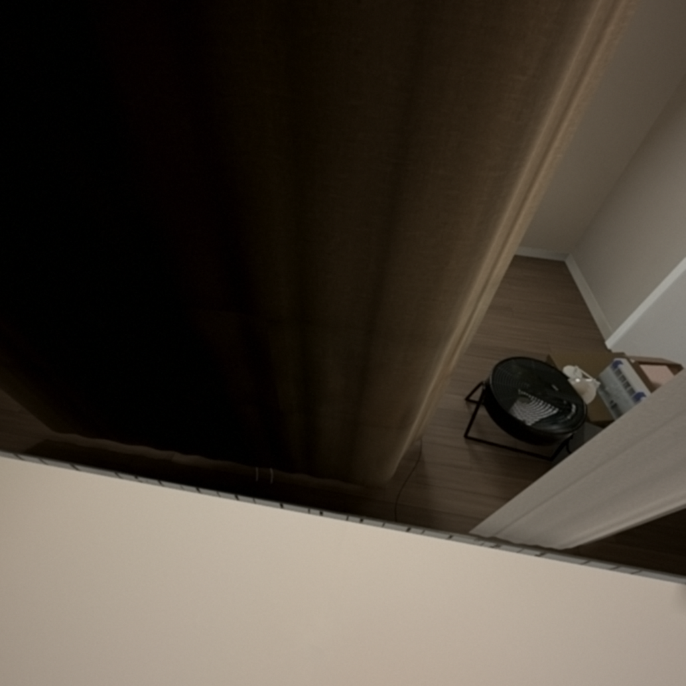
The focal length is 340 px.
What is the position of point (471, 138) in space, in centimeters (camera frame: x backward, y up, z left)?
(-57.5, 35.0, -22.0)

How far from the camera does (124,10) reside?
20.49 inches

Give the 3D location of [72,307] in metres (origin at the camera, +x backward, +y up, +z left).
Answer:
(-1.081, 0.113, 0.871)

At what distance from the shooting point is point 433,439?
2.057 m

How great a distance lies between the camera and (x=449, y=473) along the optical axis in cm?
191.8

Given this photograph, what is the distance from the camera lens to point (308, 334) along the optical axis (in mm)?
1000

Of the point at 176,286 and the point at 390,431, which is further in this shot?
the point at 390,431

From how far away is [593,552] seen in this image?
5.545 ft

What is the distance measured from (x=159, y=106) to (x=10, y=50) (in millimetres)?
254

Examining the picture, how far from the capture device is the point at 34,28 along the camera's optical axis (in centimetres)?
55.7

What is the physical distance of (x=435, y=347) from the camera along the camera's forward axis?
0.975 metres

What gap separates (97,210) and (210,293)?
0.309m

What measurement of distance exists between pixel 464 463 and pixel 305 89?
1959mm

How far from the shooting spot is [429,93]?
537mm

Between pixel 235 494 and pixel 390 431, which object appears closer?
pixel 390 431

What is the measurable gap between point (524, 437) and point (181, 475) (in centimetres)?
183.9

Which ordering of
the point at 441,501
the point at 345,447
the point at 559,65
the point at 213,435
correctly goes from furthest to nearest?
the point at 441,501
the point at 213,435
the point at 345,447
the point at 559,65

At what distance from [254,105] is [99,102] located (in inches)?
11.69

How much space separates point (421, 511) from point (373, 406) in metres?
0.909

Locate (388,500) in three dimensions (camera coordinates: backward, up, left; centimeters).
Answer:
(-180.5, -84.3, -24.6)

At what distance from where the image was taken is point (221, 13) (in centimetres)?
50.4

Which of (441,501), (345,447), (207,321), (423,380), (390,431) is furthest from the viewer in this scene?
(441,501)

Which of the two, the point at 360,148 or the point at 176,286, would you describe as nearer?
the point at 360,148
